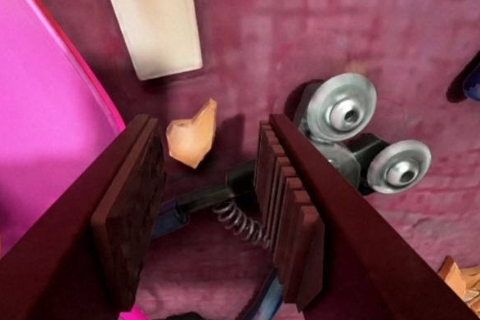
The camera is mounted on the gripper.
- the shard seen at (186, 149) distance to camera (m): 0.105
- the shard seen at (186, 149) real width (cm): 1.6
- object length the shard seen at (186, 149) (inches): 1.1
